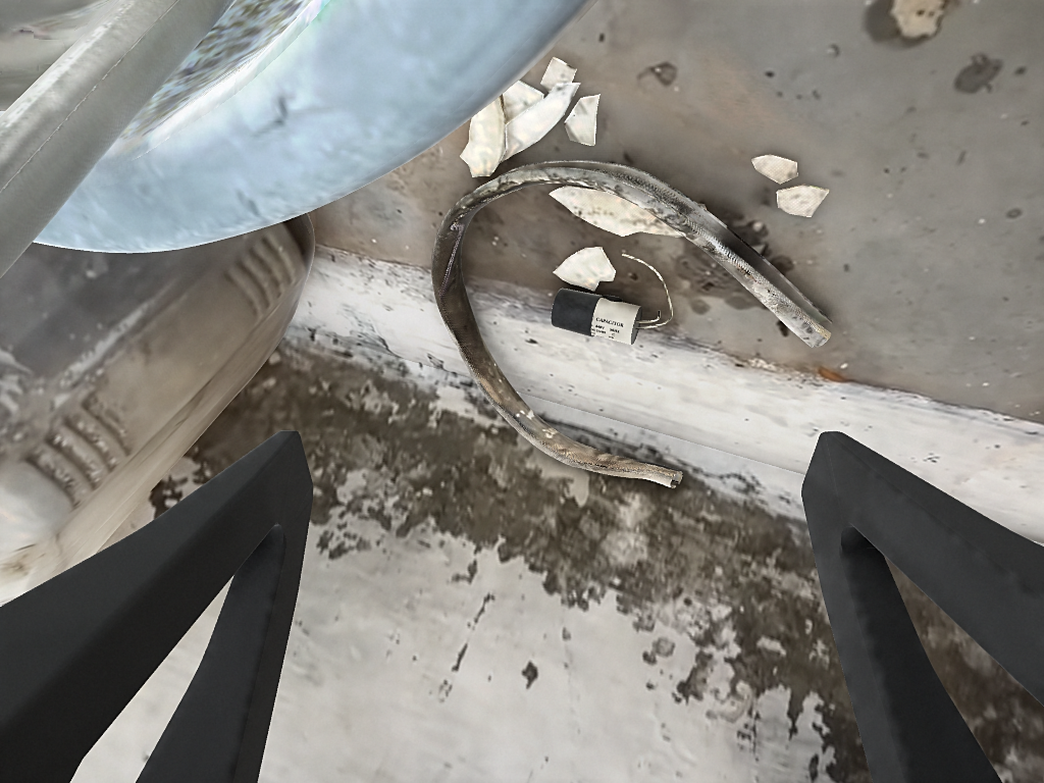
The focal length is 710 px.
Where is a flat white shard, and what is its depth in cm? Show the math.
Position in the image: (583, 124)
Edge pixels: (578, 142), (583, 96)
Apparent size = √((583 − 578)² + (142 − 96)²) = 46 px
Actual size ≈ 2.7 cm
Depth = focal length × actual size / apparent size = 710 × 2.7 / 46 = 41.7 cm
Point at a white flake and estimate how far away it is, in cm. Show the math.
Position in the image: (797, 196)
Edge pixels: (776, 194), (820, 203)
Apparent size = √((820 − 776)² + (203 − 194)²) = 45 px
Actual size ≈ 2.3 cm
Depth = focal length × actual size / apparent size = 710 × 2.3 / 45 = 36.3 cm
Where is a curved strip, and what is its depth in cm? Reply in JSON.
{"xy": [799, 323], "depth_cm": 41.9}
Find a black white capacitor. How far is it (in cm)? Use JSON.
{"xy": [617, 326], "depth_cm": 47.7}
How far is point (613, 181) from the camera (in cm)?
38.9
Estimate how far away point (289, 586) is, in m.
0.106
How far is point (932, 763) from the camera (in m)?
0.090
